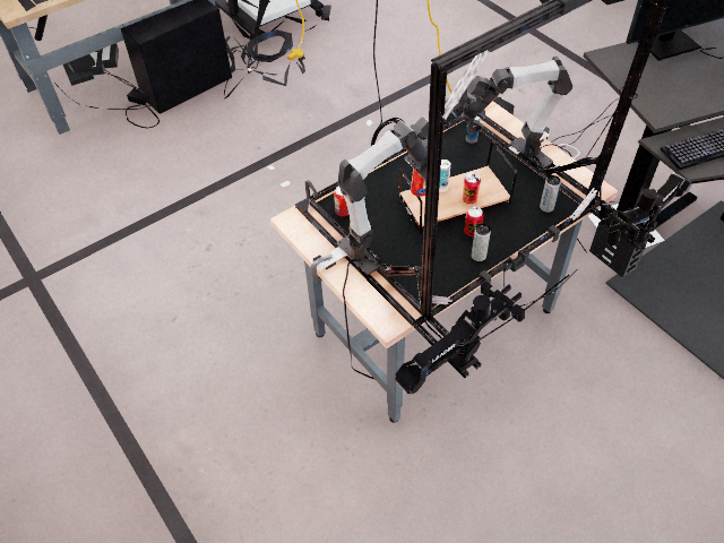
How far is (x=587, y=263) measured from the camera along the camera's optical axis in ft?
12.848

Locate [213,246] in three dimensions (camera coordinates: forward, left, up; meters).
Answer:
(4.044, 0.806, 0.138)

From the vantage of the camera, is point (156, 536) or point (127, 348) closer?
point (156, 536)

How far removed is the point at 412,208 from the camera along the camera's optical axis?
117.10 inches

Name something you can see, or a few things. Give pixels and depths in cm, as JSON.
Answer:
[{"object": "red cola can", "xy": [471, 192], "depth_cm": 292.4}, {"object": "keyboard", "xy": [691, 153], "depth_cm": 308.6}, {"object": "grey can", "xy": [548, 205], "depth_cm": 296.9}]

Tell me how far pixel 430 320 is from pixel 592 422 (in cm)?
115.0

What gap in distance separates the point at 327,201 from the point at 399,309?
2.057ft

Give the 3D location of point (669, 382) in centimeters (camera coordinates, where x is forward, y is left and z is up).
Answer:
(345.8, -142.3, -51.6)

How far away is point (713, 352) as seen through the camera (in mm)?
3538

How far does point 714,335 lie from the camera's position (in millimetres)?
3598

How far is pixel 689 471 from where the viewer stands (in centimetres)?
318.7

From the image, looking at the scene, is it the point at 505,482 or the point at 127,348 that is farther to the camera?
the point at 127,348

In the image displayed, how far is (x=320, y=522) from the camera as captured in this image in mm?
3082

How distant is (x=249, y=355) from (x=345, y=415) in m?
0.571

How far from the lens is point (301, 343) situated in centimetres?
363.7

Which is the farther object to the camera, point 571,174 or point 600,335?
point 600,335

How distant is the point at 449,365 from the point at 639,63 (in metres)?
1.634

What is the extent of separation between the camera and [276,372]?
3536mm
